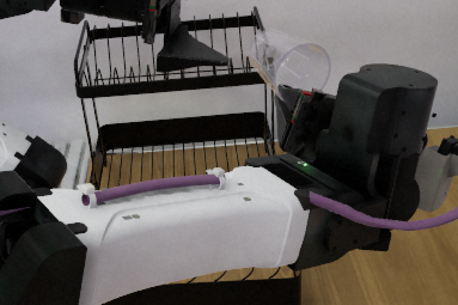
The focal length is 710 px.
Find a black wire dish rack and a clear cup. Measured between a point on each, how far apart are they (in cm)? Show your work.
Black wire dish rack: pixel (173, 127), depth ~ 120.5 cm
Clear cup: pixel (297, 54), depth ~ 74.0 cm
Difference across the image ~ 13.8 cm
Depth difference = 120.5 - 74.0 = 46.5 cm
Total distance = sqrt(difference across the image**2 + depth difference**2) = sqrt(13.8**2 + 46.5**2) = 48.5 cm
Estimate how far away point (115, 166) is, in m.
1.220
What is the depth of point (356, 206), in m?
0.490
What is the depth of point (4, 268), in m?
0.362
